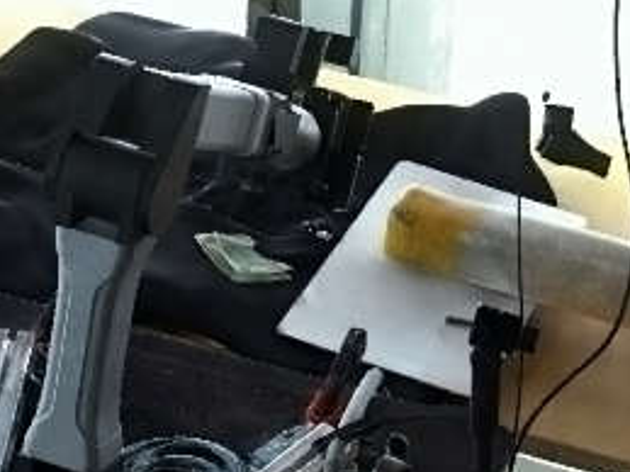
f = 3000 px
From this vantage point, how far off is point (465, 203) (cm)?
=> ~280 cm
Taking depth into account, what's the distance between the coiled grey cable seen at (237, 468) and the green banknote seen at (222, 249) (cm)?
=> ~33 cm
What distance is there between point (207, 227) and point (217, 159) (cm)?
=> ~10 cm
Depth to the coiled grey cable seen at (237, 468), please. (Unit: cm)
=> ~252 cm
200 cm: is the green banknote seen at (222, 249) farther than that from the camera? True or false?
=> true
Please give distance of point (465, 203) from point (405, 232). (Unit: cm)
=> ~7 cm
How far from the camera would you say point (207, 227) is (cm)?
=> ~285 cm
